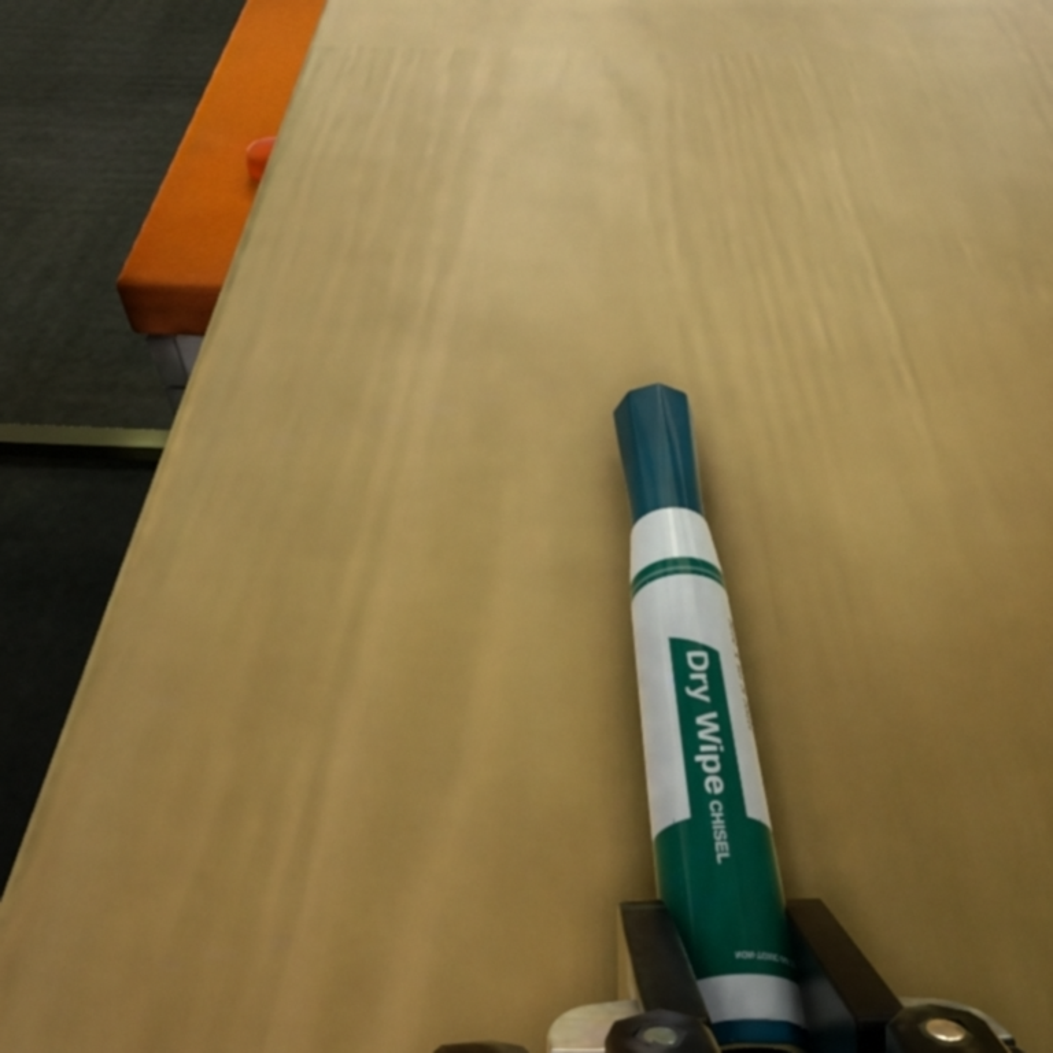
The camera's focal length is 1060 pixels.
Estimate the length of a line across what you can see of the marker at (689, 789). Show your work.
True span ≈ 1.8 cm
Opposite edges: (648, 797), (760, 776)
Apparent span = √((760 - 648)² + (797 - 776)²) = 114 px
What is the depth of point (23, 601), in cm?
115.2
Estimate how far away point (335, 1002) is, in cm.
16.4
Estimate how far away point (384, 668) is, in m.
0.201
